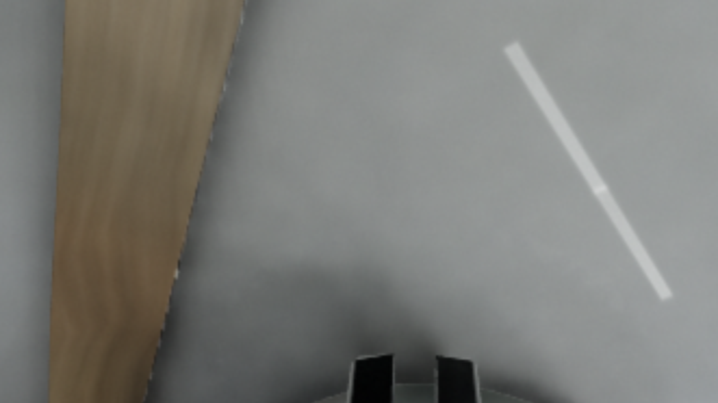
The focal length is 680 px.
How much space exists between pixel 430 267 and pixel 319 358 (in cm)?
4.2

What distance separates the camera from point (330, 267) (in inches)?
5.89

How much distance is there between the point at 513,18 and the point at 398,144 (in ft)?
0.104

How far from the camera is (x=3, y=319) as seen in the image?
166 mm

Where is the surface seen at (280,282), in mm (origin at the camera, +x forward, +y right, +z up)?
(153, -17, -18)

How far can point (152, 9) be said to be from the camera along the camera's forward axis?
10.4cm

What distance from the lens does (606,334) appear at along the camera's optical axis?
16.0 cm

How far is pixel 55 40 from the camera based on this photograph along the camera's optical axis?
0.117 m

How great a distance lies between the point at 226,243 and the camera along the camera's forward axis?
14.6 cm

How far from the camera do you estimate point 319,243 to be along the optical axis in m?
0.145

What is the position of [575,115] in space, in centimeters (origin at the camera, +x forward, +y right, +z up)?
(12.1, 4.0, 1.6)

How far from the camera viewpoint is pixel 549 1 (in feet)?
0.350

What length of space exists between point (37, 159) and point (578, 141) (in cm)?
10.2
